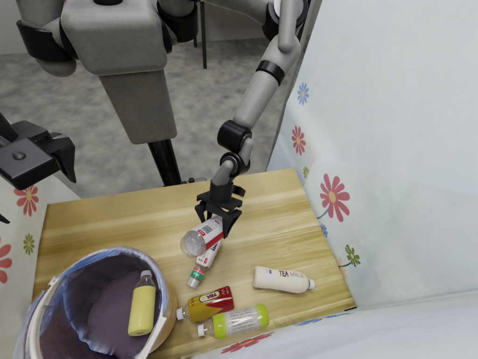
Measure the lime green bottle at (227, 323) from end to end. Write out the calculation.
Real size ≈ 19.7 cm
Edges: (203, 330), (268, 313)
Apparent size = √((268 − 203)² + (330 − 313)²) = 67 px
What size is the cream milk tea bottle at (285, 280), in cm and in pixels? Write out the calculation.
Real size ≈ 19.2 cm
Edges: (253, 276), (309, 284)
Apparent size = √((309 − 253)² + (284 − 276)²) = 57 px
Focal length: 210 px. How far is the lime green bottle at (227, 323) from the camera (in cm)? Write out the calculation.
Distance from the camera = focal length × real size / apparent size = 210 × 19.7 / 67 = 61.7 cm
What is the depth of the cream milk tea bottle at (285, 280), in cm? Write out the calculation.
Distance from the camera = focal length × real size / apparent size = 210 × 19.2 / 57 = 70.7 cm
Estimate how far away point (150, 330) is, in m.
0.515
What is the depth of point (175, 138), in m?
2.052
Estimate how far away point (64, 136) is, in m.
0.295
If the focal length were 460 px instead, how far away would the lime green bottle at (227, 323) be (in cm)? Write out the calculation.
Distance from the camera = focal length × real size / apparent size = 460 × 19.7 / 67 = 135.3 cm
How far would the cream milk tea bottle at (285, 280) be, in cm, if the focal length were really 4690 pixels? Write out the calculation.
Distance from the camera = focal length × real size / apparent size = 4690 × 19.2 / 57 = 1579.8 cm
